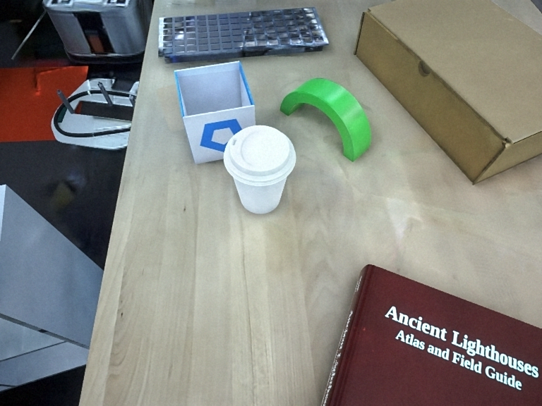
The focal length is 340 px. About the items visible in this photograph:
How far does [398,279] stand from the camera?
372mm

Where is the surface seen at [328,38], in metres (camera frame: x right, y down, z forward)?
(0.110, -0.315, 0.660)

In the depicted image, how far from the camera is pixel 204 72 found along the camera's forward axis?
1.562 ft

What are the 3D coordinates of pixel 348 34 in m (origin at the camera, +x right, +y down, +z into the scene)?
(0.149, -0.326, 0.667)

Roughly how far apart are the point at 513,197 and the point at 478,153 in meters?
0.09

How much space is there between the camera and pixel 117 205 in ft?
1.51

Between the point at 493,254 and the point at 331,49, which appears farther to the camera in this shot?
the point at 331,49

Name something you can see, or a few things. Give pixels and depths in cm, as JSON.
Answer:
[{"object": "green arch", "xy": [355, 122], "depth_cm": 47.5}]

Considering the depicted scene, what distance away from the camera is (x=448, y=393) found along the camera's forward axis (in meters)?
0.32

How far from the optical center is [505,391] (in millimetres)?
319

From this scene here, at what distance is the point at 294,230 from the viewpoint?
445 mm

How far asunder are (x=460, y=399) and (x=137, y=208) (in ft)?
1.36

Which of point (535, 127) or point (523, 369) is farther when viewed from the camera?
point (535, 127)

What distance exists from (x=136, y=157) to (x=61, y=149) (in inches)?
54.53

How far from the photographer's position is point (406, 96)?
548 millimetres

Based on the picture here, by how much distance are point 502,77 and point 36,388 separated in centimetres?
146.8

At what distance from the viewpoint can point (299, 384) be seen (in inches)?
13.89

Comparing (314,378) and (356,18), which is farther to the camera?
(356,18)
